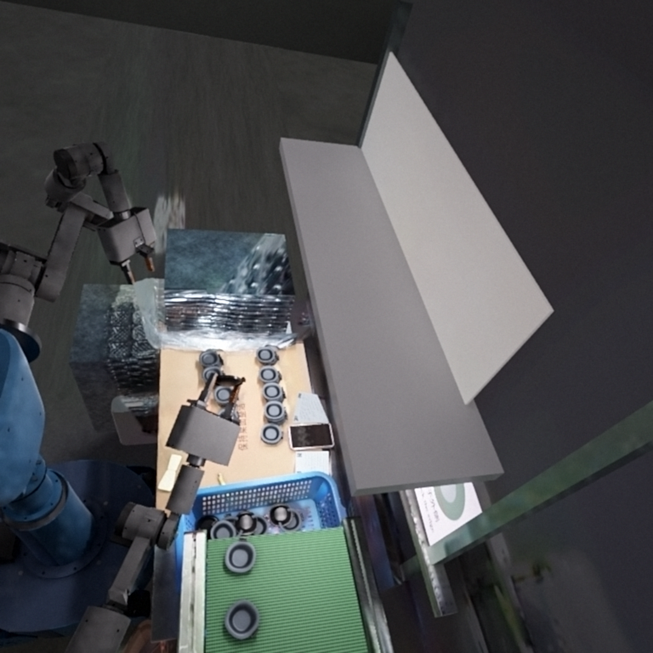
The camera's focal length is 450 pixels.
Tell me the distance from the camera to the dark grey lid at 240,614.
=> ~33.7 in
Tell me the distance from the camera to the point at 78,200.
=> ~46.5 in
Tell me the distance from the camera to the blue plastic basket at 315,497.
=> ~49.1 in
